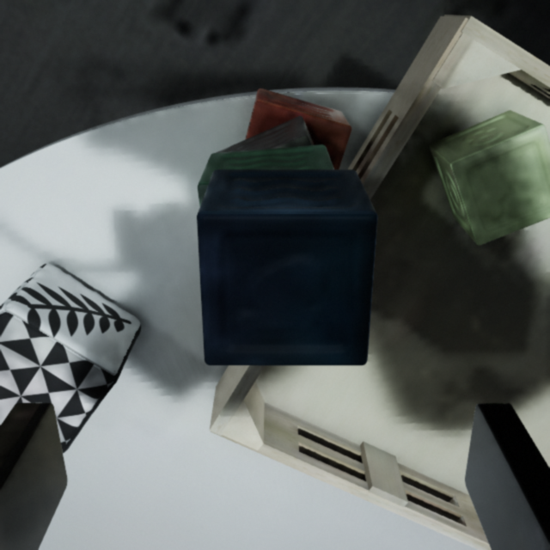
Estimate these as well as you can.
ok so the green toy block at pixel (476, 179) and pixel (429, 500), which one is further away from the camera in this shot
Pixel (429, 500).
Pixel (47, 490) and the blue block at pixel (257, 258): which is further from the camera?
The blue block at pixel (257, 258).
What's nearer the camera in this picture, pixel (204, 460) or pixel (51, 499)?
Pixel (51, 499).
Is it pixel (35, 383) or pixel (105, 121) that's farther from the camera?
Pixel (105, 121).
